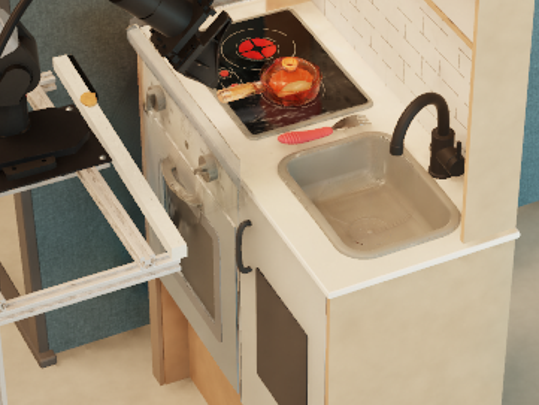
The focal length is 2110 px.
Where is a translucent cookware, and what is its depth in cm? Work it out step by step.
Location: (294, 67)
Endpoints: (259, 73), (319, 73)
Size in the image = 319 - 259 = 60 px
True size ≈ 8.3 cm
Distance from the camera = focal length · true size / size in the image = 2110 · 8.3 / 60 = 291.9 cm
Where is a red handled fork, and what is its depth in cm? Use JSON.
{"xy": [293, 138], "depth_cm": 289.5}
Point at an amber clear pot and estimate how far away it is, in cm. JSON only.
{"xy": [257, 85], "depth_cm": 296.3}
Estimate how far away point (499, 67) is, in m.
2.618
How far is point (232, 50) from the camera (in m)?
3.074
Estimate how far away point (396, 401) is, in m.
2.861
